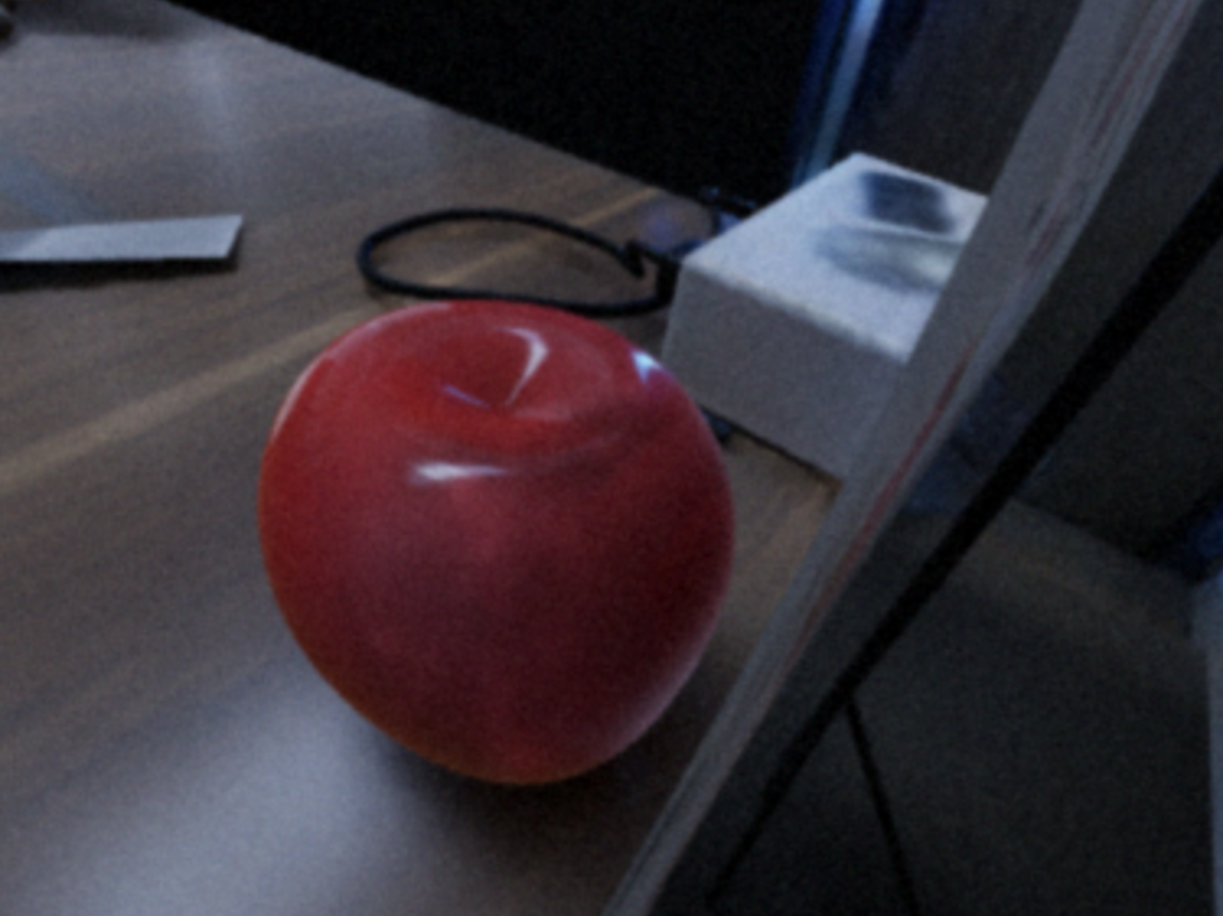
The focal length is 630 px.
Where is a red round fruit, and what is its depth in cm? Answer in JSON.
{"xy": [490, 444], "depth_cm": 7.4}
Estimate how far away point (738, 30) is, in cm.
127.3
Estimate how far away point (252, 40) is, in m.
0.444
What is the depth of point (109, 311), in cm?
20.3
